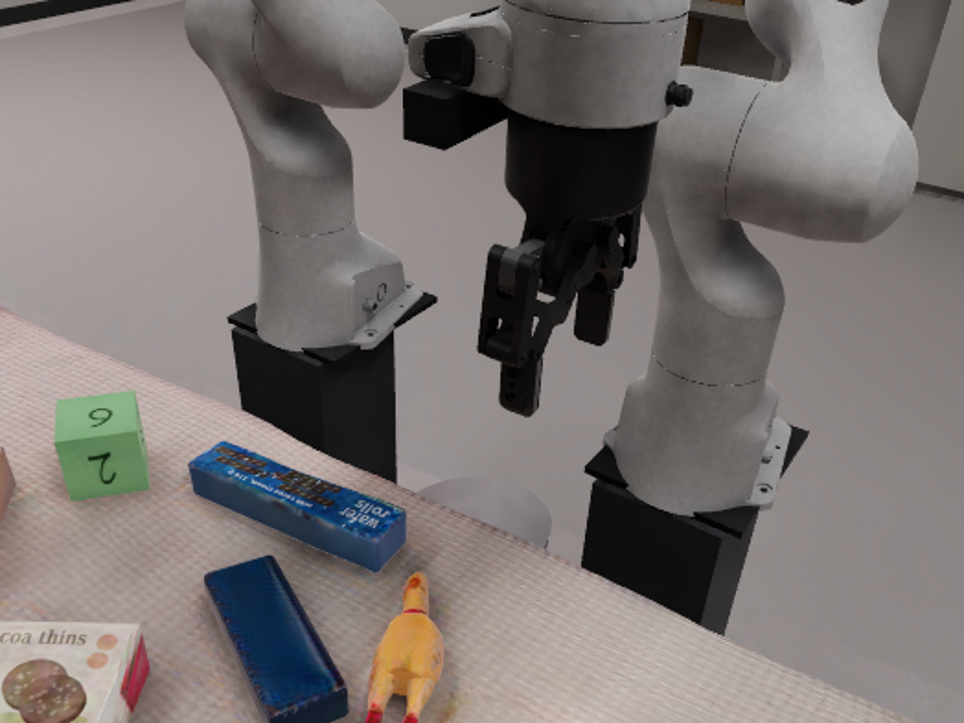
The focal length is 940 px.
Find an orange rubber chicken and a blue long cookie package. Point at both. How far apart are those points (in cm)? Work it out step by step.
Orange rubber chicken: at (416, 654), depth ≈ 70.0 cm
Blue long cookie package: at (333, 519), depth ≈ 81.5 cm
Gap across the image ≈ 12.4 cm
Depth gap = 81.5 - 70.0 = 11.5 cm
Distance = √(gap across the image² + depth gap²) = √(12.4² + 11.5²) = 16.9 cm
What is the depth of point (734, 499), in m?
0.911
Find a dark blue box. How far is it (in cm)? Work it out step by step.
Location: (267, 631)
Edge pixels: (235, 663), (314, 627)
Apparent span = √((314 - 235)² + (663 - 627)²) = 87 px
True span ≈ 6.3 cm
Distance = focal length × true span / apparent span = 940 × 6.3 / 87 = 68.1 cm
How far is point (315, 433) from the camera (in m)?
1.152
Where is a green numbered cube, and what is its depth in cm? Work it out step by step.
Location: (81, 440)
Edge pixels: (92, 395), (108, 494)
Apparent span = √((108 - 92)² + (494 - 395)²) = 100 px
True span ≈ 9.5 cm
Distance = focal length × true span / apparent span = 940 × 9.5 / 100 = 89.3 cm
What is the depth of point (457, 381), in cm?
239.5
